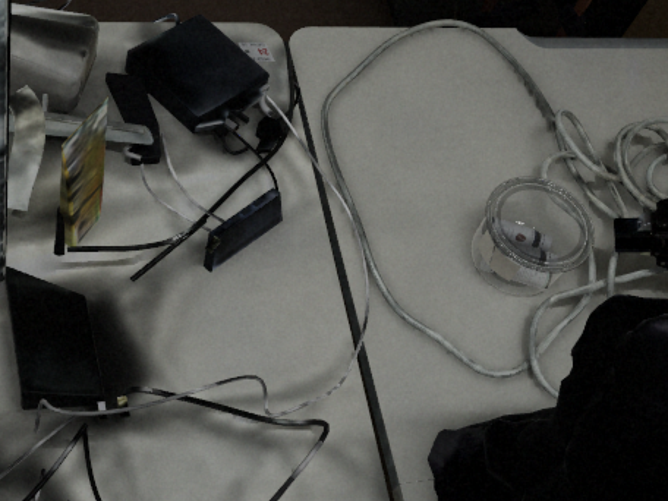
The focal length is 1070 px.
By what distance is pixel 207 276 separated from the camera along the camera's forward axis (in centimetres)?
112.6

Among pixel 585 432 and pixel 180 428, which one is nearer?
pixel 585 432

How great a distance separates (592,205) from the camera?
1.32 metres

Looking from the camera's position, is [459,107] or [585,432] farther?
[459,107]

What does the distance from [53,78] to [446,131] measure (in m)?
0.47

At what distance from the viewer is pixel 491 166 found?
51.51 inches

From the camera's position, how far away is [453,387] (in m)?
1.14

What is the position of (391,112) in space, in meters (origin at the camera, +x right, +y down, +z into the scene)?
(0.070, -0.169, 1.311)

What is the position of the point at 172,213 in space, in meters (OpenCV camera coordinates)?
(-0.176, -0.041, 1.155)

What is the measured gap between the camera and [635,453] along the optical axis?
2.492ft

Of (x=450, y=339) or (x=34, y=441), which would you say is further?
(x=450, y=339)

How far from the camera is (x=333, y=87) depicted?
1.31 metres

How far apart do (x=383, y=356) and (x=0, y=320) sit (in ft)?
1.29

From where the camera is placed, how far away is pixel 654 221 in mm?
1143

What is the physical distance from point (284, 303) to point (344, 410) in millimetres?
133

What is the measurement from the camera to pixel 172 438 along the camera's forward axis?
1023mm

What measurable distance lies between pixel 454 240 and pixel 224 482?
404 millimetres
